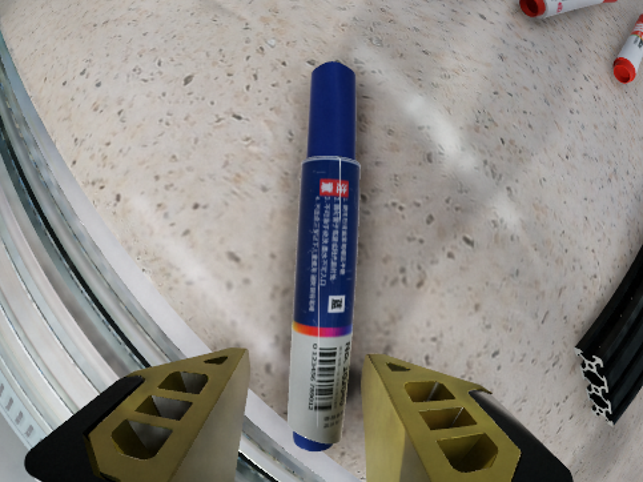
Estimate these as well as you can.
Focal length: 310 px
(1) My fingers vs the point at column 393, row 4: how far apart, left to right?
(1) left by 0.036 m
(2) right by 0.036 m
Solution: 2
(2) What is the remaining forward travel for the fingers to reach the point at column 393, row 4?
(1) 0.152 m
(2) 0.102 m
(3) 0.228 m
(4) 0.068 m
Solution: 4
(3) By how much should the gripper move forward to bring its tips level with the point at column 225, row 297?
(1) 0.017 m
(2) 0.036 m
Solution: 1
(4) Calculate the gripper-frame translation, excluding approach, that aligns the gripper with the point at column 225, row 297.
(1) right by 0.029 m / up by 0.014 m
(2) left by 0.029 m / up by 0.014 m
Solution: 2
